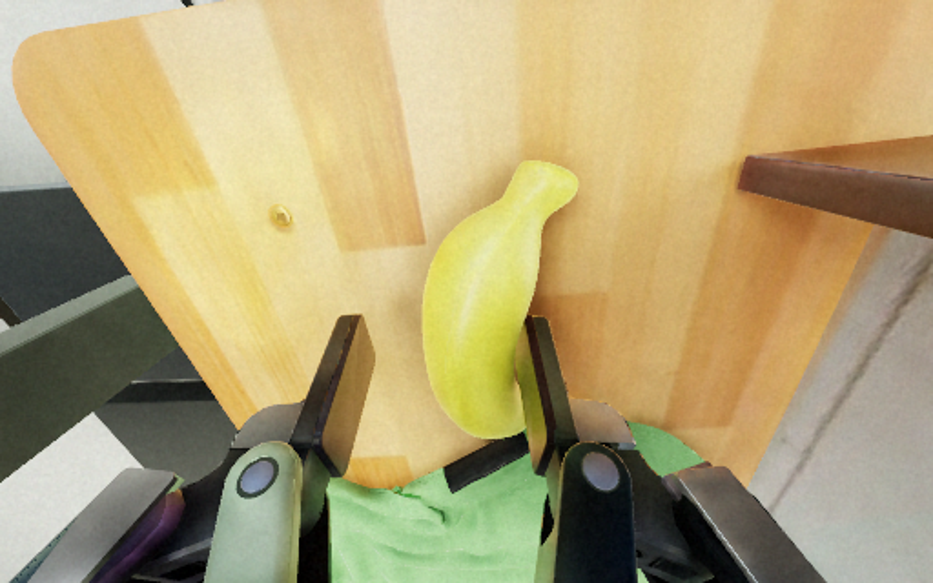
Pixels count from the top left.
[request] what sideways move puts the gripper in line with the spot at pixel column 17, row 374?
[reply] 36 centimetres to the left.
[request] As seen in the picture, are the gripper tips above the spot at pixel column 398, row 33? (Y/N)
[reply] N.
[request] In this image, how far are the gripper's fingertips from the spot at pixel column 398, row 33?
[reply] 8 centimetres.
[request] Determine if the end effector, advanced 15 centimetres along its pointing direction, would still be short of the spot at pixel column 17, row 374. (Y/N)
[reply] N.
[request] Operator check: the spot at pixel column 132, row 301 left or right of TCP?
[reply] Left.
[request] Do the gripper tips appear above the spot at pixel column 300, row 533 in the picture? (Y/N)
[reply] Y.
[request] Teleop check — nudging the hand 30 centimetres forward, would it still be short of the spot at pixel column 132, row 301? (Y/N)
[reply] N.
